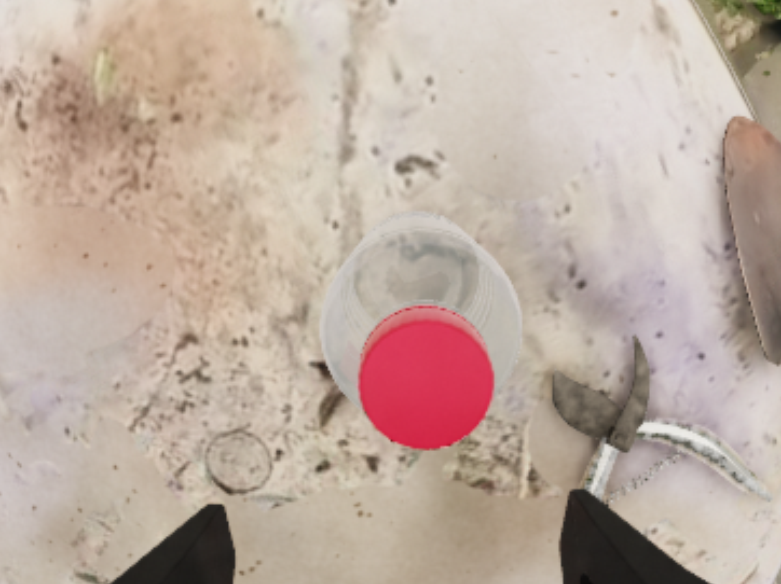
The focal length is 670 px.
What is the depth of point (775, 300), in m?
0.34
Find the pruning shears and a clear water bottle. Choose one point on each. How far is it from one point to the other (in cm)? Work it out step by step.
Pruning shears: pixel (572, 410), depth ≈ 35.3 cm
Clear water bottle: pixel (374, 289), depth ≈ 18.0 cm
Offset across the image ≈ 10.7 cm
Depth offset = 35.3 - 18.0 = 17.3 cm
Total distance = √(offset across the image² + depth offset²) = √(10.7² + 17.3²) = 20.3 cm
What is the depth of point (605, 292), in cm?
34.1
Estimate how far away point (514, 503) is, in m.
0.37
